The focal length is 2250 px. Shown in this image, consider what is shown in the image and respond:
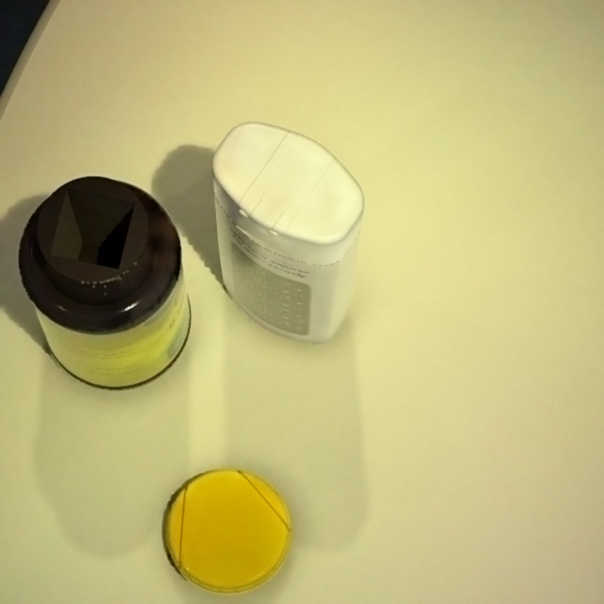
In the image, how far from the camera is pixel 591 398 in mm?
762

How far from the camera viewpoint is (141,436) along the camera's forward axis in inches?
29.83

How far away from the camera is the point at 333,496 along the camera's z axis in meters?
0.75

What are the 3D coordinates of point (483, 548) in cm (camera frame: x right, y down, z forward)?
(6.1, 8.2, 74.8)

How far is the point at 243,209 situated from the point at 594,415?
0.555ft

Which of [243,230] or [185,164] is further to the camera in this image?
[185,164]

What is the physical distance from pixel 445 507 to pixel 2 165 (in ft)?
0.64

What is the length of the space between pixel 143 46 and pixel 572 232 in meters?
0.17

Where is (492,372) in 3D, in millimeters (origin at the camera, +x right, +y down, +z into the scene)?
(65, 24, 765)

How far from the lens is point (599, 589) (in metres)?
0.74

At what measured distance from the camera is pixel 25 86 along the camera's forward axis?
2.597ft

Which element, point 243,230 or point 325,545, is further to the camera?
point 325,545

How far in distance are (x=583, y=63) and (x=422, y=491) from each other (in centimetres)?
16.5

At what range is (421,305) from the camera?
77.1 cm

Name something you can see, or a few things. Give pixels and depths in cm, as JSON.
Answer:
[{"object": "dark bottle", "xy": [129, 271], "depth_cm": 66.6}, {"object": "small white bottle", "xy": [286, 312], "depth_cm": 73.4}]

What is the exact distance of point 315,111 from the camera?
0.79 metres

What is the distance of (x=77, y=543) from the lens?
29.44 inches
